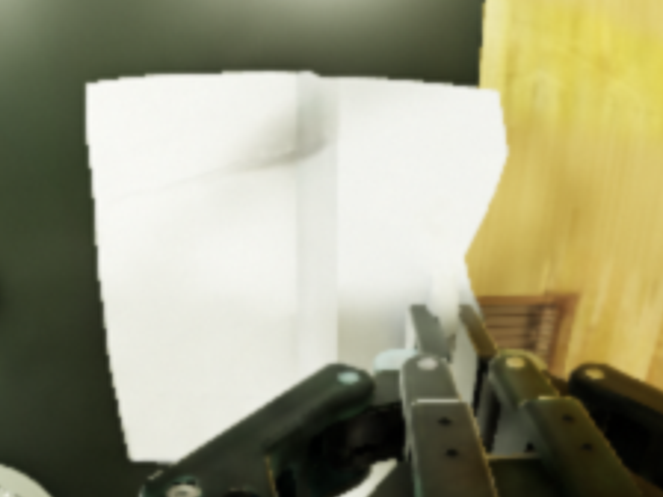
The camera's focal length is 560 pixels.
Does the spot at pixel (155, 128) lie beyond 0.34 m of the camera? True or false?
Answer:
false
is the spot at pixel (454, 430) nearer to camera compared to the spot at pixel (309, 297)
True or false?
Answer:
true
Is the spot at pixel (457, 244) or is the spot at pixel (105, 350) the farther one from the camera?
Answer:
the spot at pixel (105, 350)
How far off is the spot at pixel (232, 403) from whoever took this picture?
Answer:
0.233 m
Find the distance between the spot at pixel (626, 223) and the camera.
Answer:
1.009 m
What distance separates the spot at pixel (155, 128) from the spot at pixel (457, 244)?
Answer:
0.117 m
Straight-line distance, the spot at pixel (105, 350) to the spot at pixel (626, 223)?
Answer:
1.039 m
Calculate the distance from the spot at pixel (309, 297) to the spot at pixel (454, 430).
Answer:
0.119 m
